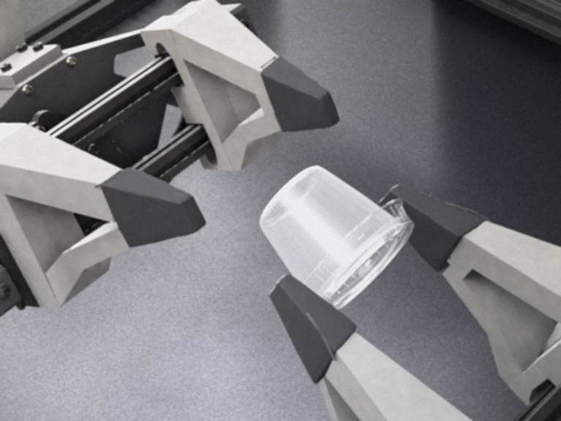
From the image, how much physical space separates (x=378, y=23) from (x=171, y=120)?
15.9 cm

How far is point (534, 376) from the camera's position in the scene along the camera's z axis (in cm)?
49.7

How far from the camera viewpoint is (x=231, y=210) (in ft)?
2.811

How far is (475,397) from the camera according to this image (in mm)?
749

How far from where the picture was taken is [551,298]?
0.468 meters

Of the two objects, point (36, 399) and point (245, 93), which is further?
point (36, 399)

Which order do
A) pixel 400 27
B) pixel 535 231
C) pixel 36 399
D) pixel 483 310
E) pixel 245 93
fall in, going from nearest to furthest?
1. pixel 483 310
2. pixel 245 93
3. pixel 36 399
4. pixel 535 231
5. pixel 400 27

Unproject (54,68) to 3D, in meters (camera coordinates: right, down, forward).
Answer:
(-0.085, -0.054, 0.565)

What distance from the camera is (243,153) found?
0.565m

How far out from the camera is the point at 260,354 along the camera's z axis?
77.7 cm

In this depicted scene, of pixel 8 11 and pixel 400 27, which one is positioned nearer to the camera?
pixel 8 11

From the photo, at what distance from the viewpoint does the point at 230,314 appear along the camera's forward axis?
0.798 metres

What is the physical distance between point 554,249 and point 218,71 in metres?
0.144

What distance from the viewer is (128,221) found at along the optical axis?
488 mm

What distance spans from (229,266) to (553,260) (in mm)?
369

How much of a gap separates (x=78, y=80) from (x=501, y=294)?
0.606 ft

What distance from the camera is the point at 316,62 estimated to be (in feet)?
3.123

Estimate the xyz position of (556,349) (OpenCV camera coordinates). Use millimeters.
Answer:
(89, 44, 480)

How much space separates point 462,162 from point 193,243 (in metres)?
0.166

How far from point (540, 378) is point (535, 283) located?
1.67 inches

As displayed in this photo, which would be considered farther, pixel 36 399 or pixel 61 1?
pixel 61 1

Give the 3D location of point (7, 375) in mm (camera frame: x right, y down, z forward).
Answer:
(-141, 85, 775)

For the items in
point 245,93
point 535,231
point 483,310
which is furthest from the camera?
point 535,231
